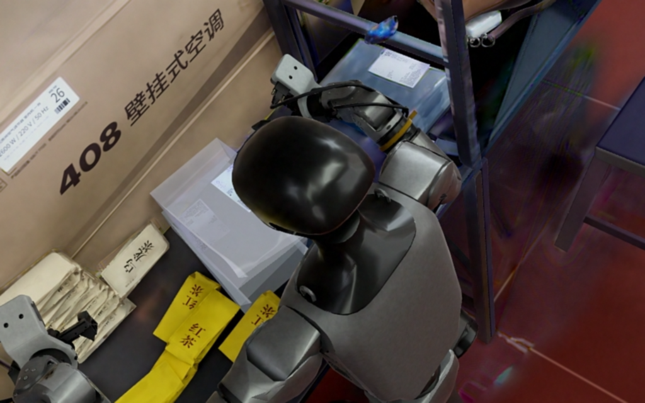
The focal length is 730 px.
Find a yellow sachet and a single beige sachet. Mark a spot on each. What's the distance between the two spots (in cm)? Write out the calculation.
Yellow sachet: at (193, 335), depth ≈ 115.9 cm
Single beige sachet: at (153, 247), depth ≈ 126.8 cm
Gap across the image ≈ 16.0 cm
Depth gap = 126.8 - 115.9 = 10.9 cm
Straight-line distance = sqrt(gap across the image^2 + depth gap^2) = sqrt(16.0^2 + 10.9^2) = 19.4 cm
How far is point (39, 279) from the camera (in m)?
1.087
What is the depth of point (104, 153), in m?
1.123
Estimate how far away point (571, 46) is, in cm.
237.0
